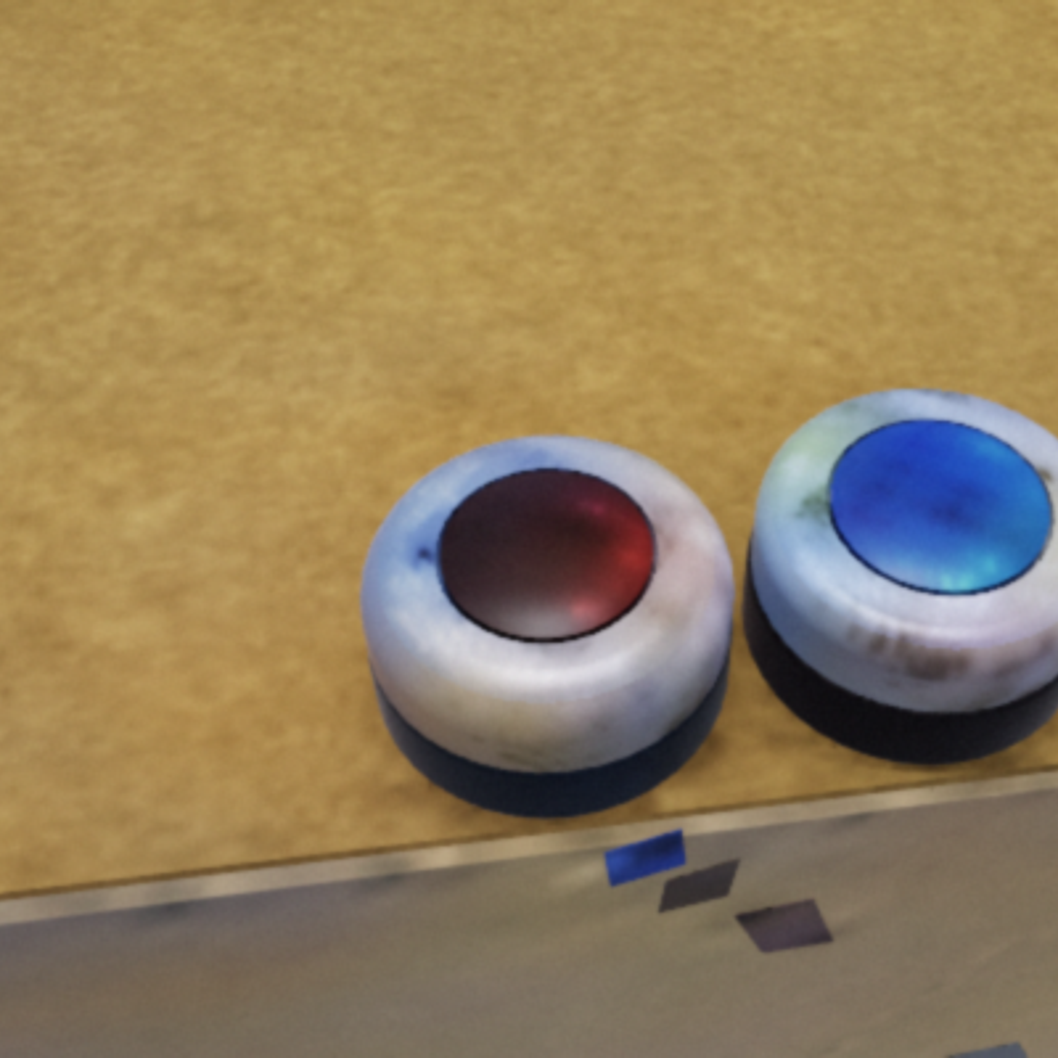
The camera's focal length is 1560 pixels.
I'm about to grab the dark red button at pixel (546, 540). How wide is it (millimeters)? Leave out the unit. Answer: 39
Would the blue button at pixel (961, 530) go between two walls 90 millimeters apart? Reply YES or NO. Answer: YES
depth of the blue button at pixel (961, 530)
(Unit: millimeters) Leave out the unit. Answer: 295
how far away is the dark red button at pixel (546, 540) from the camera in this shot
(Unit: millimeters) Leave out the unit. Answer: 288
